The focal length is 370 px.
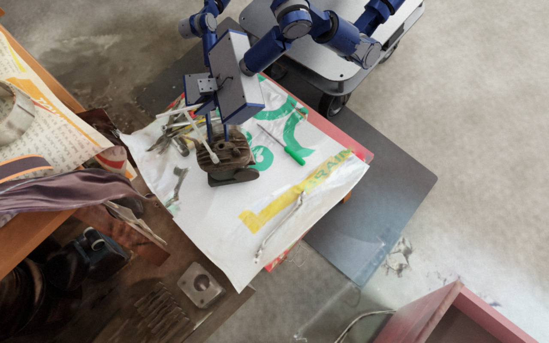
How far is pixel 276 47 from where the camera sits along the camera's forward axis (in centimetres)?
59.9

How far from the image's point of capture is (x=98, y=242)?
105.4cm

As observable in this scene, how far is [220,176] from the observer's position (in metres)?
1.113

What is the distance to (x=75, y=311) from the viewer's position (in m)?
1.152

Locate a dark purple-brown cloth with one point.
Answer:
[67,184]

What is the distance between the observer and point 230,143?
1045mm

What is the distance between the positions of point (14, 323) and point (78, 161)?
0.637m

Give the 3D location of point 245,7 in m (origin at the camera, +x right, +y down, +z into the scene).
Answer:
(-0.108, -0.617, 1.399)

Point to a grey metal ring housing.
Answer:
(23,108)

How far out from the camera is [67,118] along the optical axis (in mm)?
743

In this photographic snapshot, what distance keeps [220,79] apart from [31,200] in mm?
369

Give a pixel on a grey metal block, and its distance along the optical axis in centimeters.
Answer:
[202, 298], 108.4 centimeters

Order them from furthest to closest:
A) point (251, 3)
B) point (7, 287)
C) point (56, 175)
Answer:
point (251, 3) > point (7, 287) > point (56, 175)

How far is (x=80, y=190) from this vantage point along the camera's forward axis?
1.986 feet

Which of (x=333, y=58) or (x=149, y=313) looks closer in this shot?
(x=149, y=313)

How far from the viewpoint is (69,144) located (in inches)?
26.04

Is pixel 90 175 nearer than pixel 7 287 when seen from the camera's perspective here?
Yes

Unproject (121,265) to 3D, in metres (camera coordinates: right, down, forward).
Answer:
(-0.486, 0.298, 1.180)

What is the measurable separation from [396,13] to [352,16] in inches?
5.98

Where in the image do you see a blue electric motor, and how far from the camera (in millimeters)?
(82, 250), 1087 millimeters

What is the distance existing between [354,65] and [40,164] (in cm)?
95.6
